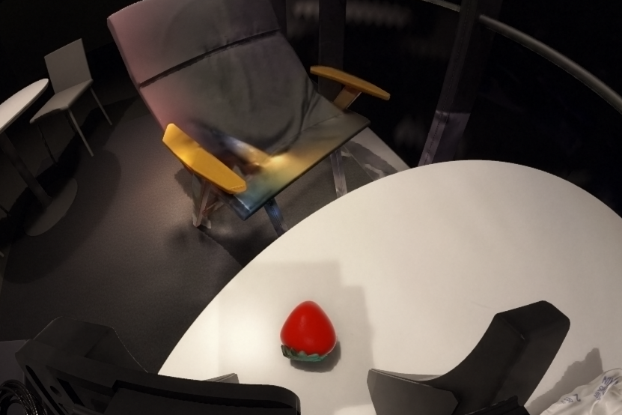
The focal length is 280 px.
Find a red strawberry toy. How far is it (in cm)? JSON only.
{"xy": [311, 340], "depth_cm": 19.0}
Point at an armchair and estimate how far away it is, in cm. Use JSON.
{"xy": [240, 82], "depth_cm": 96.8}
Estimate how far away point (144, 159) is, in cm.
158.9
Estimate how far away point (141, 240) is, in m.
1.186
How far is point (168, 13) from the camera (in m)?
0.691
